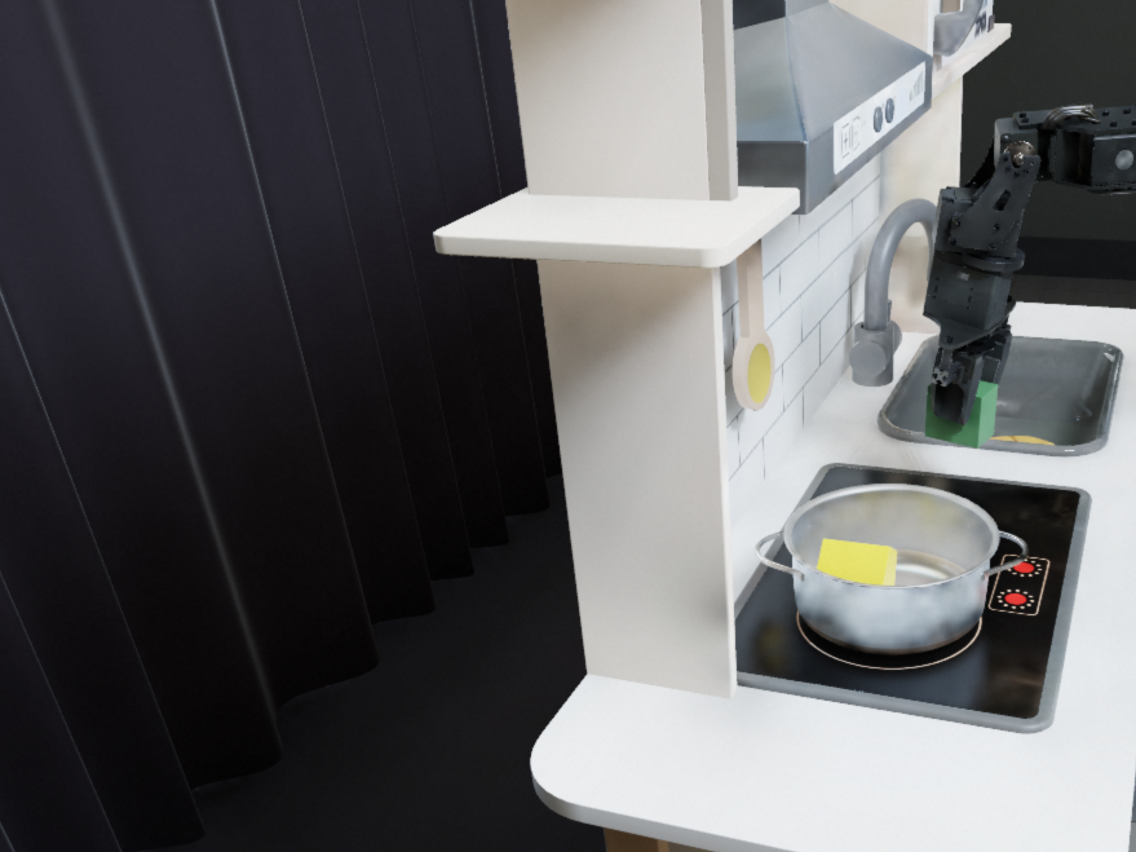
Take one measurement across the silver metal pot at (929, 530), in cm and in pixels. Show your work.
Physical span ≈ 12.6 cm
Edge pixels: (808, 501), (973, 626)
Span in the image = √((973 − 808)² + (626 − 501)²) = 207 px
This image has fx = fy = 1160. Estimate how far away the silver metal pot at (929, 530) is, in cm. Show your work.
Depth = focal length × physical span / span in the image = 1160 × 12.6 / 207 = 70.6 cm
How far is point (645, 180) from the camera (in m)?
0.498
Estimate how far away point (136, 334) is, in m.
1.183
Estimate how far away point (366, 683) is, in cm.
160.5
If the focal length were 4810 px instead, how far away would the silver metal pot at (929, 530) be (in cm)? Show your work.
Depth = focal length × physical span / span in the image = 4810 × 12.6 / 207 = 292.8 cm
